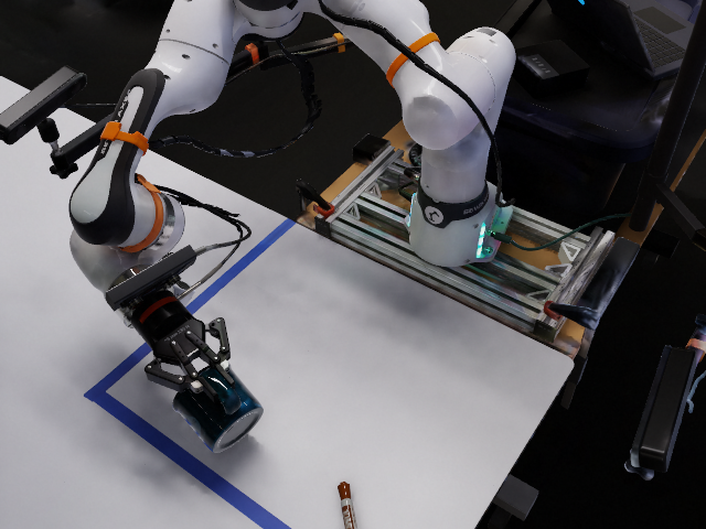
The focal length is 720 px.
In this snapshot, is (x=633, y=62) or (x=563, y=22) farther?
(x=563, y=22)

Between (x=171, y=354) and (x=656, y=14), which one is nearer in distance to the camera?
(x=171, y=354)

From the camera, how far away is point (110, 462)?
109.0cm

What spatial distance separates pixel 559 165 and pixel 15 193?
1131 millimetres

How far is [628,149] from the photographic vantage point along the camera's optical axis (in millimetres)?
1246

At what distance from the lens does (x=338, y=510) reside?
1028 millimetres

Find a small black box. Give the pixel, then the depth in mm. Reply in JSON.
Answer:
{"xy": [545, 71], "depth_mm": 1345}

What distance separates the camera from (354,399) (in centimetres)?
115.6

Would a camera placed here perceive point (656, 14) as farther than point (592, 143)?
Yes

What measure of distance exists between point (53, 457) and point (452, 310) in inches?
27.47

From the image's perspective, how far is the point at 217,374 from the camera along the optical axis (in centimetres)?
100.3

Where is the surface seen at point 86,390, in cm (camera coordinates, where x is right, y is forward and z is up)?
(-44.0, 118.1, -20.9)

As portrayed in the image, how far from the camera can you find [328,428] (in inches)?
44.15

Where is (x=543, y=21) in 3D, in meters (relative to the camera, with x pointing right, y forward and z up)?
(0.413, 1.555, 0.529)

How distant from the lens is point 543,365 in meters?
1.193

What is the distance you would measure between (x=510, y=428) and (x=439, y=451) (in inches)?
4.69

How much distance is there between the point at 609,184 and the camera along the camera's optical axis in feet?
4.481

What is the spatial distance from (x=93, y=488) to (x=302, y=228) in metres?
0.621
